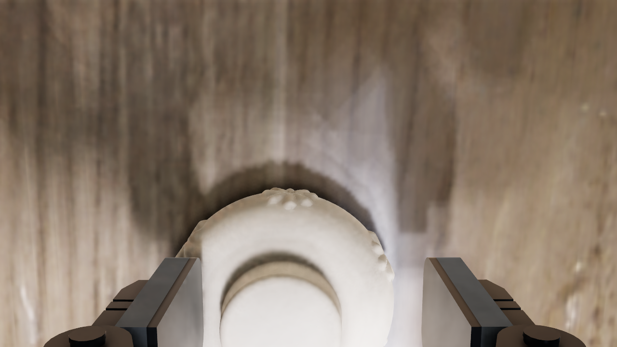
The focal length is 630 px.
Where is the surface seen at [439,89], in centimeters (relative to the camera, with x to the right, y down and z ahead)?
(3.1, -2.0, 14.8)

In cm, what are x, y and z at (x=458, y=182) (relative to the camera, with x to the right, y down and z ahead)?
(3.6, 0.2, 15.3)

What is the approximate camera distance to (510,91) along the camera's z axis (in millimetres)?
149

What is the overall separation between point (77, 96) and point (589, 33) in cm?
11.9

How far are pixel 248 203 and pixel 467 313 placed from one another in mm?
57

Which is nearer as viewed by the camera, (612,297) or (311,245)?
(311,245)

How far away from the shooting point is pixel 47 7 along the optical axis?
0.143m

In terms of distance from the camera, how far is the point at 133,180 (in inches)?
5.95

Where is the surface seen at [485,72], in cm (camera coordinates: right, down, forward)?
(4.1, -2.4, 14.8)

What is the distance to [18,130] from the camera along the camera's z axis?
14.8cm

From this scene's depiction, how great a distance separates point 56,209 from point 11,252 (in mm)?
16

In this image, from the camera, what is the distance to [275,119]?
5.86 inches

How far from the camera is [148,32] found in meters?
0.144

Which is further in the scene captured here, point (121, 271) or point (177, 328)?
point (121, 271)

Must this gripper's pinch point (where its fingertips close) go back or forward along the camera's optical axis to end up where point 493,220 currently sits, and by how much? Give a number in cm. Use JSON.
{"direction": "forward", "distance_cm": 2.3}

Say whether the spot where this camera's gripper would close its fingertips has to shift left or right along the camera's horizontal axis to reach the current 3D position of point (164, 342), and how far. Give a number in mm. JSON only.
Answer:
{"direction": "left", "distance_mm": 24}

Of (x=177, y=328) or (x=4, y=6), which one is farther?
(x=4, y=6)

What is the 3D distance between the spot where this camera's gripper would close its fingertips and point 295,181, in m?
0.034

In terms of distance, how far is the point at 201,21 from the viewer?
0.144 m

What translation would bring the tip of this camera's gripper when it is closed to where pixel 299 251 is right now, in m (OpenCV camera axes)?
(-0.003, -0.011, 0.005)

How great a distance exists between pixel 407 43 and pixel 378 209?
4.0cm

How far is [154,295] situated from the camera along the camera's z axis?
0.360 feet

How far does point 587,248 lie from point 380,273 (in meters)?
0.056

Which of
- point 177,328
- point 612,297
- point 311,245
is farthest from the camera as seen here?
point 612,297

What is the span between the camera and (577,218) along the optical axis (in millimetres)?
155

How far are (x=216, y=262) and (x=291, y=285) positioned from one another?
0.062 feet

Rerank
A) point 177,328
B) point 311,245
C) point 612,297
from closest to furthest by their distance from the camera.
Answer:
point 177,328 < point 311,245 < point 612,297
